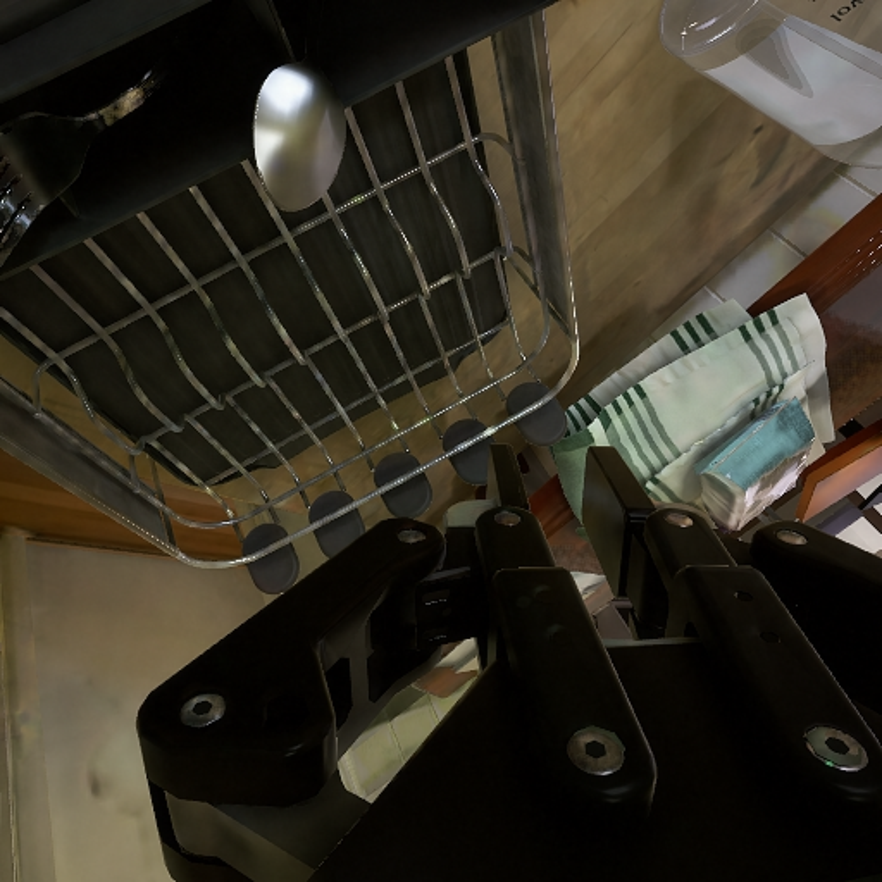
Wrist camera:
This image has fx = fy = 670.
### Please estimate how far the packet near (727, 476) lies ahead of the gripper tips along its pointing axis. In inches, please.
13.2

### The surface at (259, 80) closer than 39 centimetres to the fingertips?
yes

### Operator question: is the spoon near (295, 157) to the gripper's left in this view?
yes

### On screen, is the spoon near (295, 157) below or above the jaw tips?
above

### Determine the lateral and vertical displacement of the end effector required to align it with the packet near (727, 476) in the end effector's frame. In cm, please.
right by 21.2; down by 16.1

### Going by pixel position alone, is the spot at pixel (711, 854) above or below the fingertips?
below

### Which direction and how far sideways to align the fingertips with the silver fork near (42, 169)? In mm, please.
left by 161

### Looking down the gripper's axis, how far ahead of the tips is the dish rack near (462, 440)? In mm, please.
338

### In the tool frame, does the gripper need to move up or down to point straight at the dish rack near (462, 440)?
down

